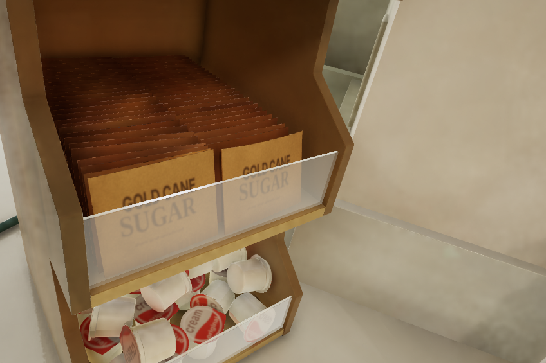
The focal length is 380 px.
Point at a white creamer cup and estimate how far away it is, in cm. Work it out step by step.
Location: (140, 346)
Edge pixels: (123, 353), (175, 339)
Span in pixels = √((175 - 123)² + (353 - 339)²) = 54 px
Physical span ≈ 3.6 cm
Depth = focal length · physical span / span in pixels = 380 · 3.6 / 54 = 25.3 cm
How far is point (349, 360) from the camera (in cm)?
32.1
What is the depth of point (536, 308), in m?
0.316
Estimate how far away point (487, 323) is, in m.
0.338
